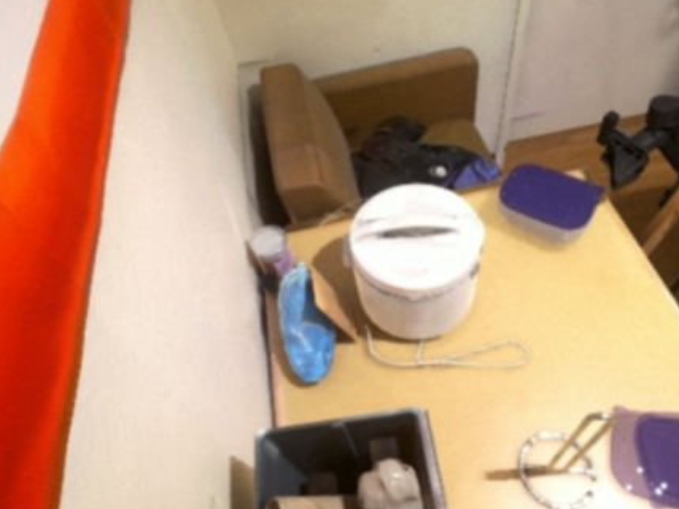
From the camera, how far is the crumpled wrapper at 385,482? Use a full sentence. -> The scene depth at the crumpled wrapper at 385,482 is 578 millimeters.
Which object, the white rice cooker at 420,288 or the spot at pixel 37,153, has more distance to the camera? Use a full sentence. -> Comparing the spot at pixel 37,153 and the white rice cooker at 420,288, the more distant object is the white rice cooker at 420,288.
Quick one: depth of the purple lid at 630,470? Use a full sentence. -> From the viewpoint of this photo, the purple lid at 630,470 is 870 millimeters away.
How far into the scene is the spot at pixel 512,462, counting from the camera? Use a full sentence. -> The scene depth at the spot at pixel 512,462 is 917 millimeters.
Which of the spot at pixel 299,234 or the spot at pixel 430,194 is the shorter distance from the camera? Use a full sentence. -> In this photo, of the spot at pixel 299,234 and the spot at pixel 430,194, the one closer to the camera is the spot at pixel 430,194.
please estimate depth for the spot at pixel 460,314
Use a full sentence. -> Along the camera's viewing axis, the spot at pixel 460,314 is 1029 millimeters out.
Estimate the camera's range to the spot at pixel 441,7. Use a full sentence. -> The camera is separated from the spot at pixel 441,7 by 1697 millimeters.
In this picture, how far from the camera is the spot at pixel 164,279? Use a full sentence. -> Along the camera's viewing axis, the spot at pixel 164,279 is 647 millimeters out.
